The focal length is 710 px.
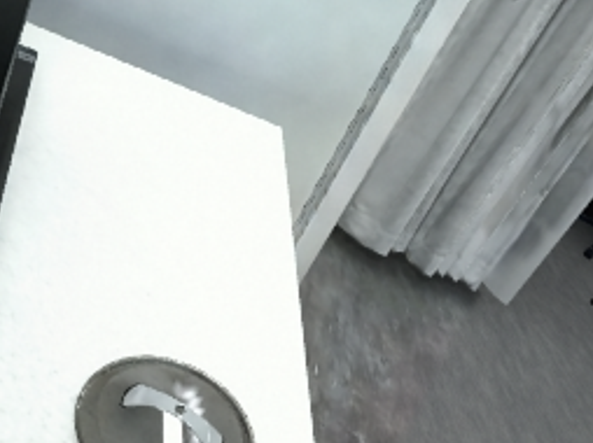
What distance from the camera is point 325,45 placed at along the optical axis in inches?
34.59

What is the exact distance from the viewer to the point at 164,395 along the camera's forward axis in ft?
1.373

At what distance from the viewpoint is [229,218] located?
2.117 ft

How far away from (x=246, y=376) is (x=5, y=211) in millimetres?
209

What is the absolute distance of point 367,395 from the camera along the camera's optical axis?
1.967m

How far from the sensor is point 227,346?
0.508 metres

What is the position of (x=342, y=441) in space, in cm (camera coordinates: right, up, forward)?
(11.4, -55.3, 177.5)

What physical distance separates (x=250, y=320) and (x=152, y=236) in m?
0.105

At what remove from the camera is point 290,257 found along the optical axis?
640mm

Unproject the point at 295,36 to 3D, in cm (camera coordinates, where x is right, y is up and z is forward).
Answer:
(-0.1, 22.3, 86.9)

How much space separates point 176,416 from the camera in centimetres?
40.8

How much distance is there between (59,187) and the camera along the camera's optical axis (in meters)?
0.563

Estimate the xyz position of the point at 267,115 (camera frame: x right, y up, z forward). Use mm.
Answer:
(-38, 136, 925)

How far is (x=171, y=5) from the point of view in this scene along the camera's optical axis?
83.5 cm

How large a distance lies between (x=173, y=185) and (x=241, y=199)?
2.74 inches

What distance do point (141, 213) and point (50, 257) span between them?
10.7 centimetres
